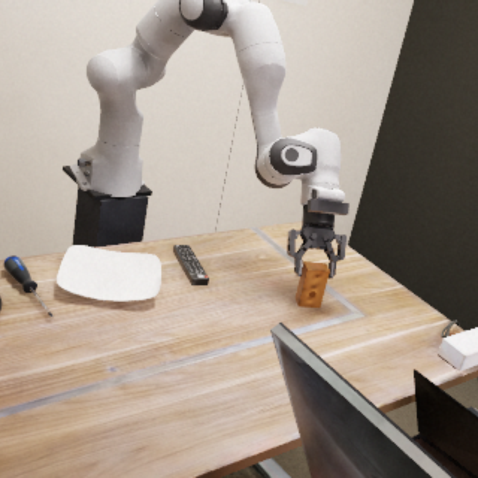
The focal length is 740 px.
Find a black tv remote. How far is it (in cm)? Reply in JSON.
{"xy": [193, 275], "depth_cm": 170.0}
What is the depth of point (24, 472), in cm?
110.2
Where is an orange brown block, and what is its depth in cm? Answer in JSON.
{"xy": [315, 284], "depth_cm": 170.6}
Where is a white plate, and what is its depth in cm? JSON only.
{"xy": [139, 284], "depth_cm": 163.3}
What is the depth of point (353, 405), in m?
0.857
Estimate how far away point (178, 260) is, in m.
1.774
